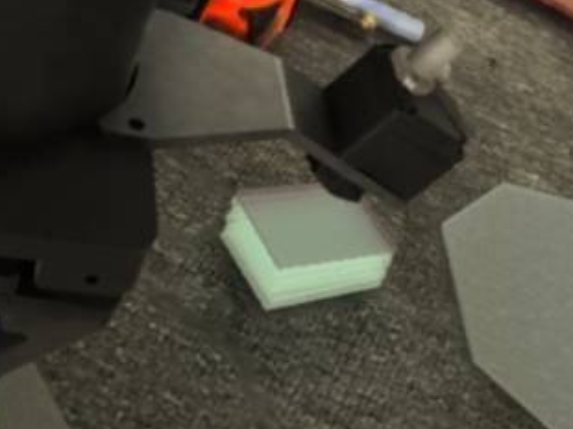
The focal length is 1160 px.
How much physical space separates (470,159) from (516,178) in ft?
0.076

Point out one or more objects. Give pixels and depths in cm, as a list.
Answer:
- glass cutter [329, 8]: 54.8 cm
- stacked glass rectangles [307, 220]: 41.4 cm

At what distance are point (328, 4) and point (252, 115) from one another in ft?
1.017

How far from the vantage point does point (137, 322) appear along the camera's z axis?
1.251 ft

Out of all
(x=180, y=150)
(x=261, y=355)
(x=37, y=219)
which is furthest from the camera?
(x=180, y=150)

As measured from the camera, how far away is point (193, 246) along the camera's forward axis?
1.359 feet

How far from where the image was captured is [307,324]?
1.332ft

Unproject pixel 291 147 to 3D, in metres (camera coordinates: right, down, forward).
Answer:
(0.002, -0.028, 0.475)

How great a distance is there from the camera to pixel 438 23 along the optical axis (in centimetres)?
59.5

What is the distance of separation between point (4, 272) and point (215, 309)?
0.555ft

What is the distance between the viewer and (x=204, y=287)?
40.2 centimetres

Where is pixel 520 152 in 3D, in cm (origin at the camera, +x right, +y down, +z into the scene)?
(10.9, -2.8, 53.2)

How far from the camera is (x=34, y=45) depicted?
0.208 meters

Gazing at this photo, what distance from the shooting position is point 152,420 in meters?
0.356

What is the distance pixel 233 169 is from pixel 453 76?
0.157m

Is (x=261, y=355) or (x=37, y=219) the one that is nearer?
(x=37, y=219)

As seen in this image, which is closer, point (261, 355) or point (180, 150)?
point (261, 355)

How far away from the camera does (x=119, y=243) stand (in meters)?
0.215
